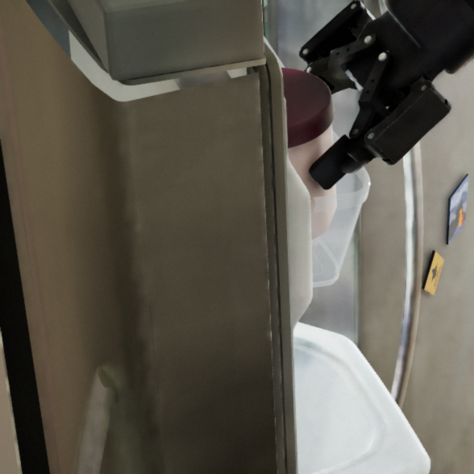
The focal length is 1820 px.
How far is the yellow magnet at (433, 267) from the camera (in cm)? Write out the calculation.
Real size ≈ 4.7 cm
Opposite edges: (427, 291), (438, 254)
Size in the image = √((438 - 427)² + (291 - 254)²) = 39 px
Distance from the camera = focal length × real size / size in the image = 1820 × 4.7 / 39 = 219.3 cm
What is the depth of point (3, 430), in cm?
175.1
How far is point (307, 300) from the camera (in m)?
1.255
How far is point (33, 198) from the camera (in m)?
1.327
